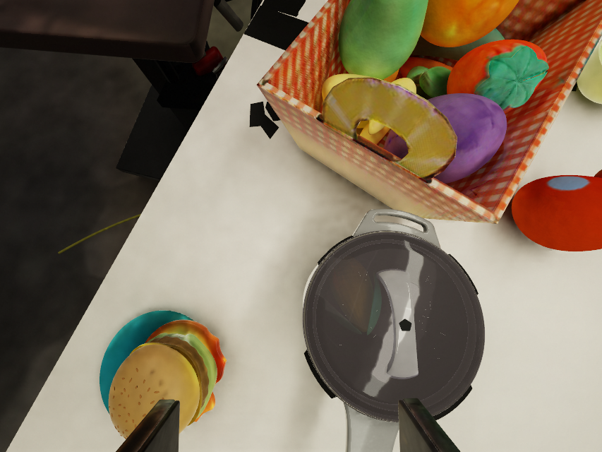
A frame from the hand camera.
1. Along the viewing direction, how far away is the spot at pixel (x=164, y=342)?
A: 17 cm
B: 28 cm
A: 17 cm
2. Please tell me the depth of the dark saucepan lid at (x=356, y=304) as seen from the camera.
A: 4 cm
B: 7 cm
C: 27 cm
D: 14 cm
D: 14 cm
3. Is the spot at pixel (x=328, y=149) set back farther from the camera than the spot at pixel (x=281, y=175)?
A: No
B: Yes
A: No
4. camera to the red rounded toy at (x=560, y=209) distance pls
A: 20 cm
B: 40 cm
A: 20 cm
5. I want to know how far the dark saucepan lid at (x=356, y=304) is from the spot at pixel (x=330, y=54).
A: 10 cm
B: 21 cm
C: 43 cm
B: 21 cm
